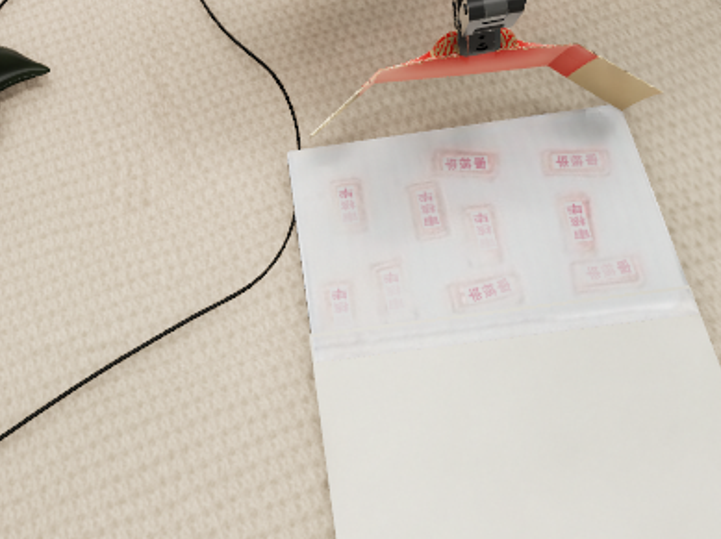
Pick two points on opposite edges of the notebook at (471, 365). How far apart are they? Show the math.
Physical size ≈ 21.5 cm
Edge pixels: (315, 386), (707, 334)
Size in pixels = √((707 - 315)² + (386 - 334)²) = 395 px
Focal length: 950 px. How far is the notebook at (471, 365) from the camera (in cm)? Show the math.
Depth = focal length · physical size / size in pixels = 950 · 21.5 / 395 = 51.7 cm
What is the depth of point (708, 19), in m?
0.64
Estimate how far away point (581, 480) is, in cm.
48.7
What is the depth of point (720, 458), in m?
0.48
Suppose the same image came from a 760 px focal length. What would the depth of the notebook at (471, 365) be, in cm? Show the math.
Depth = focal length · physical size / size in pixels = 760 · 21.5 / 395 = 41.4 cm
